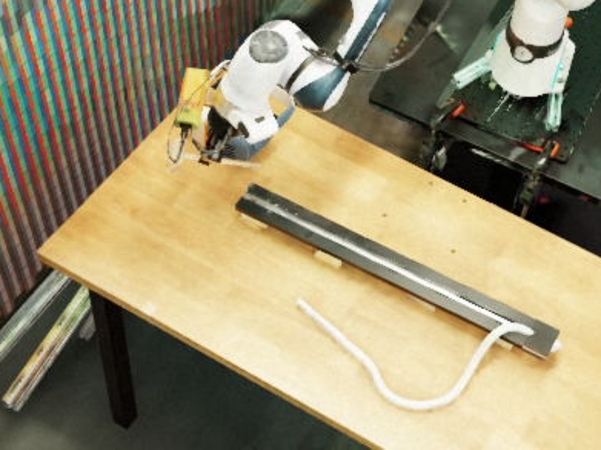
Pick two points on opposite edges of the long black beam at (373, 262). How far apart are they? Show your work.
Real span ≈ 67.8 cm
Edges: (240, 198), (555, 350)
Span in the image = √((555 − 240)² + (350 − 198)²) = 350 px
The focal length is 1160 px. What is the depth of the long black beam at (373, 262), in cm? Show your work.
Depth = focal length × real span ÷ span in the image = 1160 × 67.8 ÷ 350 = 224.7 cm
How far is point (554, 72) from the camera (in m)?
2.490
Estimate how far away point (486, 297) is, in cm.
221.6
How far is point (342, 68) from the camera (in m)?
2.045
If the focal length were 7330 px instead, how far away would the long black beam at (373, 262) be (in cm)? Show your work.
Depth = focal length × real span ÷ span in the image = 7330 × 67.8 ÷ 350 = 1419.9 cm
